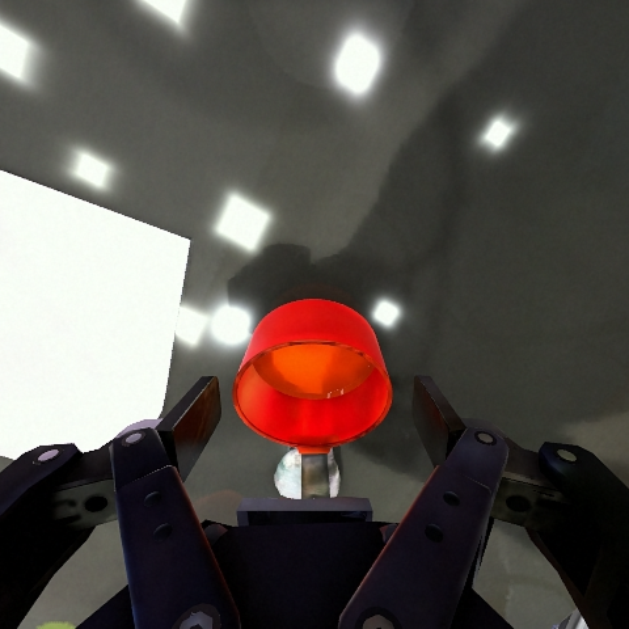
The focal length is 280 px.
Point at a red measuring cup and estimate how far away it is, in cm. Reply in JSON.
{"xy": [302, 387], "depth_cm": 16.8}
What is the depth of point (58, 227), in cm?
14.2
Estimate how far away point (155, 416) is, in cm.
17.3
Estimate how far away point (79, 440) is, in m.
0.177
